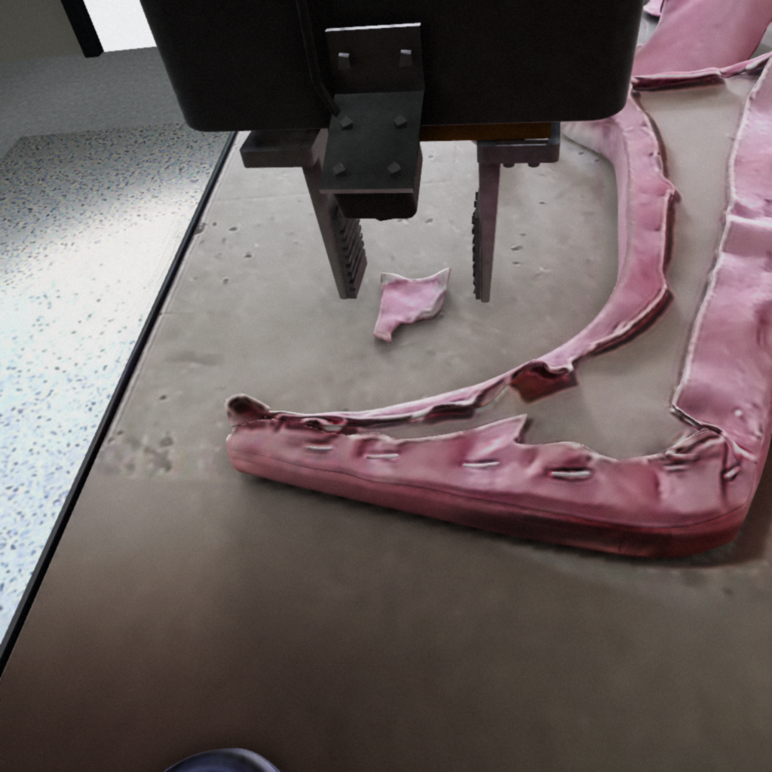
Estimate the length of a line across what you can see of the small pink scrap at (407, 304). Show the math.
Physical size ≈ 2.7 cm
Edge pixels: (380, 301), (442, 308)
Size in the image = √((442 − 380)² + (308 − 301)²) = 62 px
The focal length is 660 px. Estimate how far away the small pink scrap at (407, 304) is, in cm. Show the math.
Depth = focal length × physical size / size in the image = 660 × 2.7 / 62 = 28.7 cm
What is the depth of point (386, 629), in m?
0.190
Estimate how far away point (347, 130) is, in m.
0.192
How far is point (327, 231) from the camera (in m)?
0.253
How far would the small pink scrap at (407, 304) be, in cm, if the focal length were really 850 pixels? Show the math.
Depth = focal length × physical size / size in the image = 850 × 2.7 / 62 = 37.0 cm
